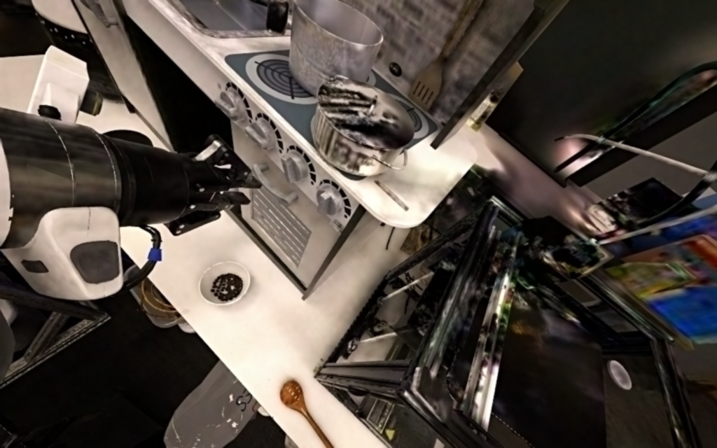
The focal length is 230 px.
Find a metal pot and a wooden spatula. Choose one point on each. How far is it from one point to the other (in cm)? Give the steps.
Metal pot: at (371, 121), depth ≈ 24.6 cm
Wooden spatula: at (433, 80), depth ≈ 39.3 cm
Offset across the image ≈ 17.9 cm
Depth offset = 39.3 − 24.6 = 14.7 cm
Straight-line distance = √(offset across the image² + depth offset²) = √(17.9² + 14.7²) = 23.2 cm
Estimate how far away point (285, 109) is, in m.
0.30
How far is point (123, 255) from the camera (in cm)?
114.2
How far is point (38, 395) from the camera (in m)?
0.96
